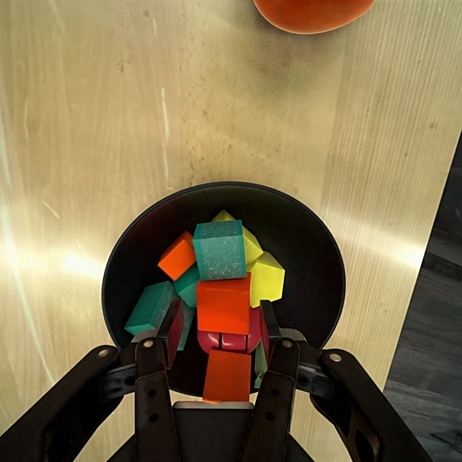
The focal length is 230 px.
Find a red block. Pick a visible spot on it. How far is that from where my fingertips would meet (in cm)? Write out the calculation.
Where the fingertips would meet: at (221, 307), depth ≈ 16.2 cm
Red block: at (226, 316), depth ≈ 16.0 cm
Ahead = object depth − fingertip depth = 16.0 − 16.2 = -0.2 cm
Right of the fingertips ≈ 0.3 cm
Down from the fingertips ≈ 0.5 cm
Total distance = √(ahead² + right² + down²) = √((-0.2)² + 0.3² + 0.5²) = 0.6 cm
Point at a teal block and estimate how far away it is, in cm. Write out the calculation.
Pixel: (214, 253)
Edges: (216, 222), (221, 279)
Span in the image = √((221 − 216)² + (279 − 222)²) = 57 px
Actual span ≈ 4.0 cm
Distance from the camera = focal length × actual span ÷ span in the image = 230 × 4.0 ÷ 57 = 16.1 cm
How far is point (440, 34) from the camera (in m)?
0.189
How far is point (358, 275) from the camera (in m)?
0.245
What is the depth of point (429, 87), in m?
0.200
